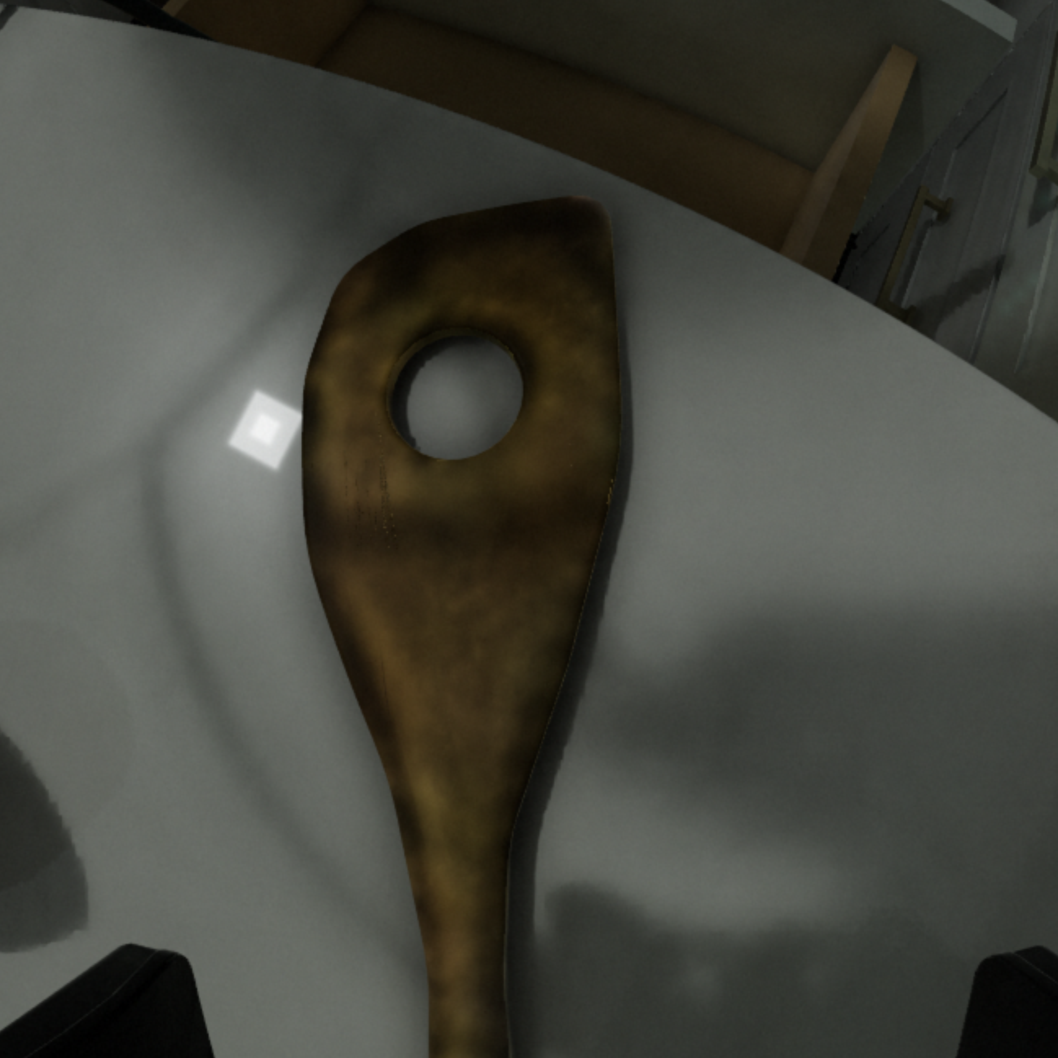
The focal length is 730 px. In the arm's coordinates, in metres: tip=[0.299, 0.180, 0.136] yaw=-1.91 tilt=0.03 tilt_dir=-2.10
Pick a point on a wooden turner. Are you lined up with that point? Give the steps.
Wooden turner: pixel (457, 571)
Where the gripper would land: (570, 818)
Gap right in the picture ≈ -0.019 m
Gap up in the picture ≈ 0.045 m
Picture right, in the arm's axes = (cos(yaw), sin(yaw)) = (cos(-1.91), sin(-1.91)) = (-0.333, -0.943)
Picture up, in the arm's axes = (-sin(yaw), cos(yaw)) = (0.943, -0.333)
Move = gap right × picture right + gap up × picture up = -0.019 × (-0.333, -0.943) + 0.045 × (0.943, -0.333) = (0.049, 0.003) m
Goal = tip + move = (0.299, 0.180) + (0.049, 0.003) = (0.348, 0.183) m
Distance to move = √(0.049² + 0.003²) = 0.049 m
Lined up (within 0.02 m)? 0.049 ≥ 0.02, so no
